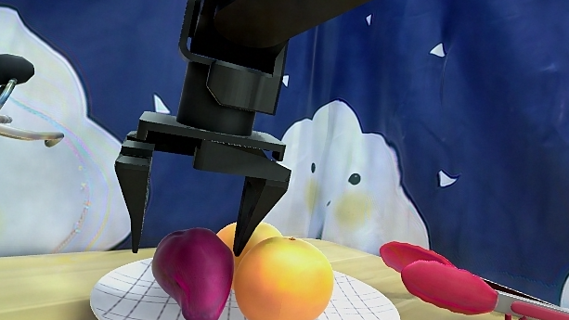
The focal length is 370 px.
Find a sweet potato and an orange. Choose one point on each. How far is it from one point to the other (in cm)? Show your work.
Sweet potato: at (195, 255), depth ~ 26.8 cm
Orange: at (281, 290), depth ~ 24.9 cm
Offset in the image plane ~ 6.8 cm
Depth offset = 26.8 - 24.9 = 1.9 cm
Straight-line distance = sqrt(offset in the image plane**2 + depth offset**2) = sqrt(6.8**2 + 1.9**2) = 7.1 cm
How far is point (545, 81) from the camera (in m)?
0.481
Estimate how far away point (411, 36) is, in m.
0.618
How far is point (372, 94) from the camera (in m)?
0.671
